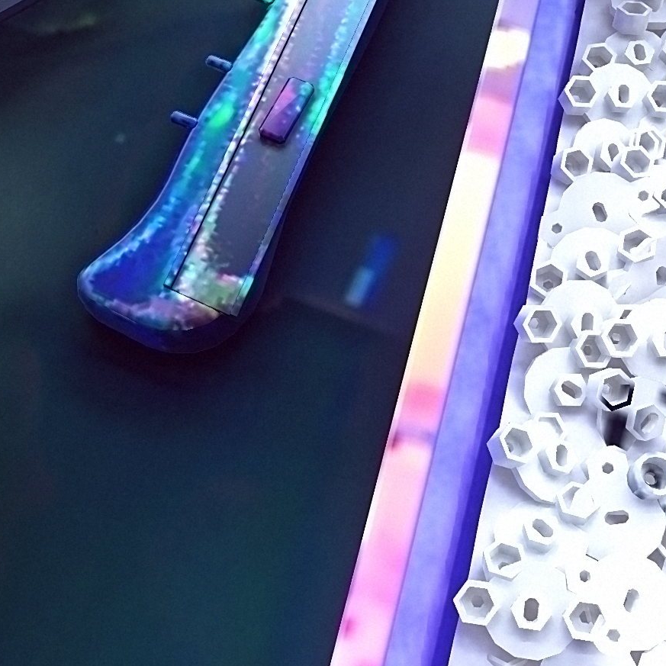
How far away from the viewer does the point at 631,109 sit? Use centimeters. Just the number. 23.1
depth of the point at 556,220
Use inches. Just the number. 8.5
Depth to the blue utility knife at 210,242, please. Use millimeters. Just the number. 216
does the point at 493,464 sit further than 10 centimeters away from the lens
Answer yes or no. yes
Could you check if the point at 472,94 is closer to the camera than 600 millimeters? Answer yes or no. yes
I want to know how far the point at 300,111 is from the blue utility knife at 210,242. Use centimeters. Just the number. 4.0
